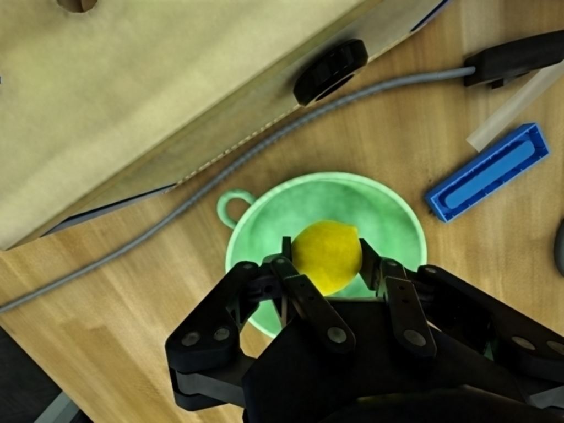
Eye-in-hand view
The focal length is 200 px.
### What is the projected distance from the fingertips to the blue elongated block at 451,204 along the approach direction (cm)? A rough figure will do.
roughly 3 centimetres

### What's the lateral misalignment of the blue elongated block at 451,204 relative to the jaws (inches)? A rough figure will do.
5 inches right

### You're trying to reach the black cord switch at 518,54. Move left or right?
right

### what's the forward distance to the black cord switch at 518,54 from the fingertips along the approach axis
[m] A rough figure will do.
roughly 0.02 metres

